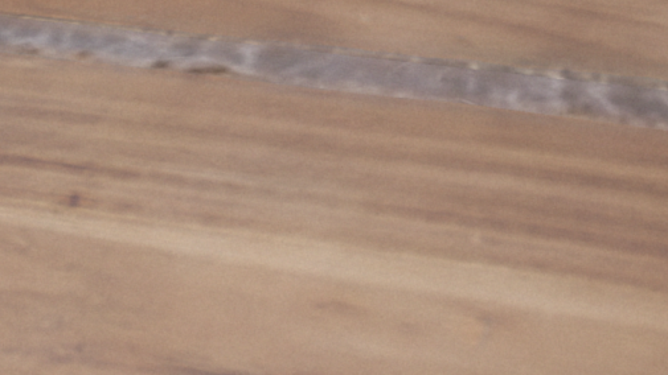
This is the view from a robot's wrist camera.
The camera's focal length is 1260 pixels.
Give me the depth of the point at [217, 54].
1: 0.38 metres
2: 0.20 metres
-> 1
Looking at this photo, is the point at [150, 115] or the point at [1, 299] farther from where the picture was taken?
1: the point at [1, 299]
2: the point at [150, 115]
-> 2
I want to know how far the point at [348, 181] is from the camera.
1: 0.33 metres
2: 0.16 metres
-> 1
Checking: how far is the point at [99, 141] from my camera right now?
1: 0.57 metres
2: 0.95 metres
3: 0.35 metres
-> 3
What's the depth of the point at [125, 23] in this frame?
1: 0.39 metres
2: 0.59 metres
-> 1
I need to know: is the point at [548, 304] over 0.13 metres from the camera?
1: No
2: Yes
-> 2
